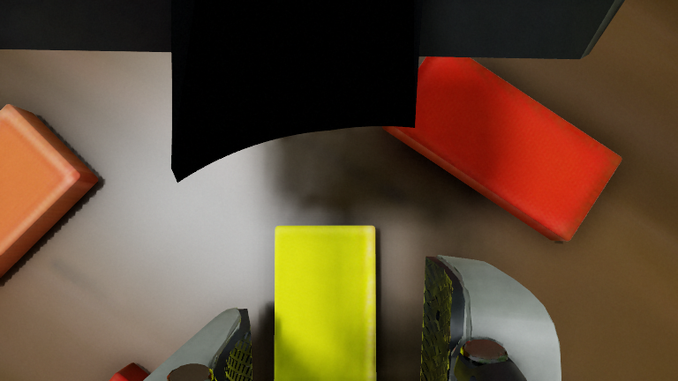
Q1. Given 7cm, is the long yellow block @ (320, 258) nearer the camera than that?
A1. no

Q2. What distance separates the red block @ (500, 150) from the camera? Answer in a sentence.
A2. The distance from the camera to the red block @ (500, 150) is 17cm.

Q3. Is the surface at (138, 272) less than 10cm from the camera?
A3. no

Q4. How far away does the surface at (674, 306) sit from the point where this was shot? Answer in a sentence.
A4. The camera sees the surface at (674, 306) at a depth of 18cm.

